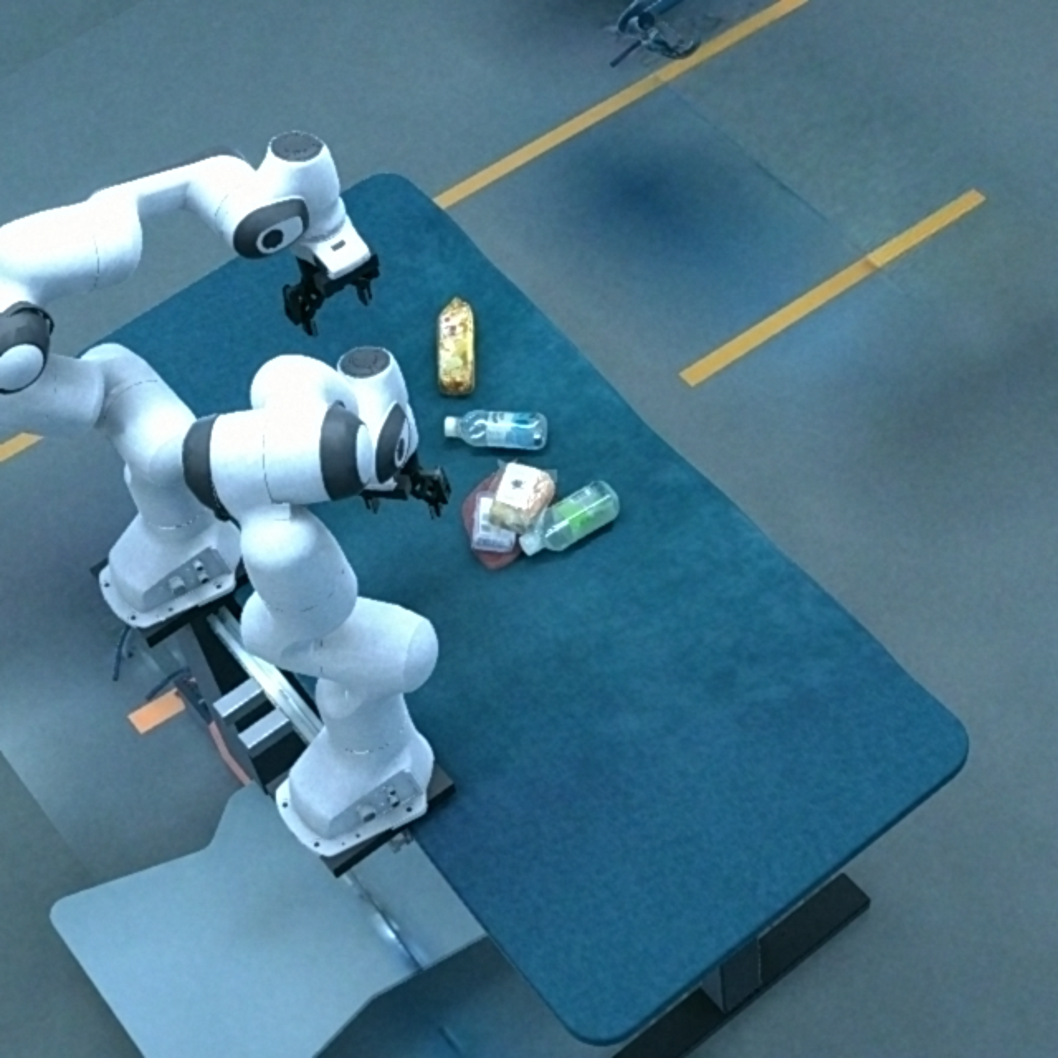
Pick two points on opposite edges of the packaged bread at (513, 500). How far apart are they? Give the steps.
True span ~ 10.2 cm
Edge pixels: (504, 532), (524, 466)
Apparent span = sqrt((524 - 504)**2 + (532 - 466)**2) = 69 px
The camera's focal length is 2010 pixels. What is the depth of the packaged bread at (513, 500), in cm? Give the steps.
Depth = focal length * true span / apparent span = 2010 * 10.2 / 69 = 297.1 cm
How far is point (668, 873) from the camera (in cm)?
266.7
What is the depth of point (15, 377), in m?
2.454
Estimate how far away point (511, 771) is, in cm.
278.6
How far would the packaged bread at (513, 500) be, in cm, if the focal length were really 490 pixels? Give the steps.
Depth = focal length * true span / apparent span = 490 * 10.2 / 69 = 72.4 cm
